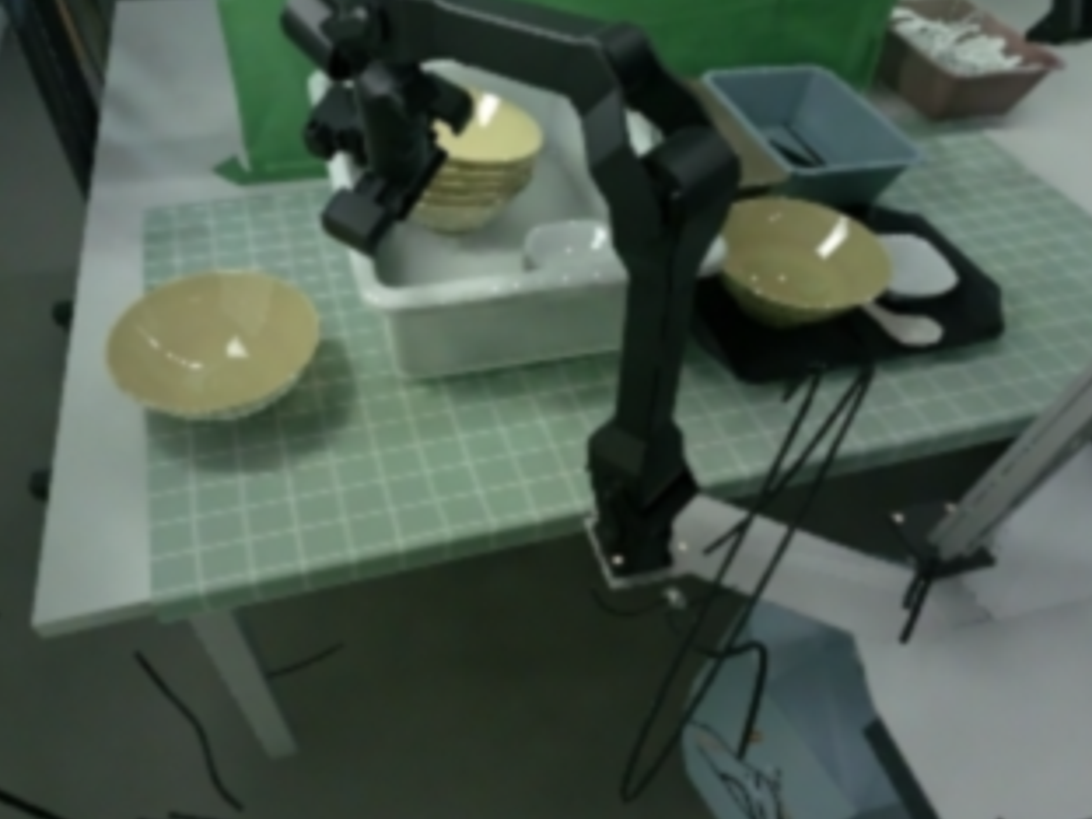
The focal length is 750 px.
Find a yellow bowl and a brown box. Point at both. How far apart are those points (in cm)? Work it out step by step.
Yellow bowl: pixel (183, 362), depth ≈ 85.2 cm
Brown box: pixel (918, 89), depth ≈ 129.1 cm
Offset in the image plane ≈ 122.3 cm
Depth offset = 129.1 - 85.2 = 43.9 cm
Distance = √(offset in the image plane² + depth offset²) = √(122.3² + 43.9²) = 129.9 cm
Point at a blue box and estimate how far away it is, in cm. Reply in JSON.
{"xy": [848, 134], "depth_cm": 115.7}
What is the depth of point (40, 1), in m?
1.231
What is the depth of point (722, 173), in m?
0.466
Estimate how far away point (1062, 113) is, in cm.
132.7
